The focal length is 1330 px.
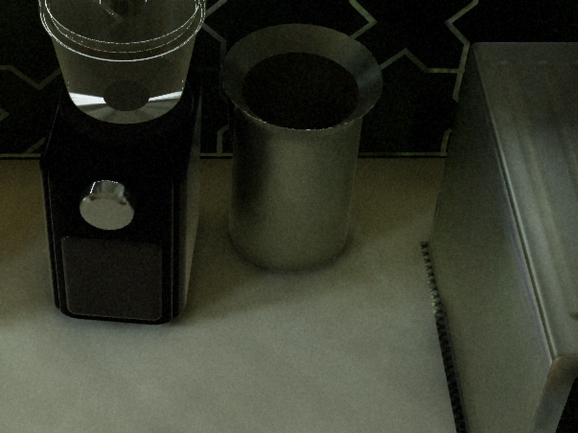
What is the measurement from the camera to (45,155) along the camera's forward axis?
1000mm

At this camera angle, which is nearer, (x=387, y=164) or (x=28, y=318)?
(x=28, y=318)

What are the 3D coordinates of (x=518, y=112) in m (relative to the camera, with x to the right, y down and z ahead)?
(0.162, -0.073, 0.935)

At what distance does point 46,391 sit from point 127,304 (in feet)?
0.308

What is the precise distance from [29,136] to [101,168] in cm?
24.2

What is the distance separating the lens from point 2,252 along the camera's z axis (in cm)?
115.3

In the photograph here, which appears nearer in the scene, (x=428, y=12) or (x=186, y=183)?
(x=186, y=183)

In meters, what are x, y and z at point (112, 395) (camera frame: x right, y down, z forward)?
(-0.140, 0.142, 1.057)

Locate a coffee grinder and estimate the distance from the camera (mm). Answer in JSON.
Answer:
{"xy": [119, 97], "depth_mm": 978}

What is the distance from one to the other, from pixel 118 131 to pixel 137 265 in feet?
0.356

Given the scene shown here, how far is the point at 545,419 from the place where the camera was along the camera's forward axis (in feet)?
2.718

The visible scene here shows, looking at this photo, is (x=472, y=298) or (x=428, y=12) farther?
(x=428, y=12)

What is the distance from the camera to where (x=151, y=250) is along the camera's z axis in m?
1.032

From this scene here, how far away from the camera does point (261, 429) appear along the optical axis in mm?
1043

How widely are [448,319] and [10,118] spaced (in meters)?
0.433

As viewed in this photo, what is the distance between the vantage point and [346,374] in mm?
1086

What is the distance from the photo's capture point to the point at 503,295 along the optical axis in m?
0.899

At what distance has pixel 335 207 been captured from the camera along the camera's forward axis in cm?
111.6

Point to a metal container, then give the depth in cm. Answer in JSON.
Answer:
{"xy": [326, 94], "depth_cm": 113.3}
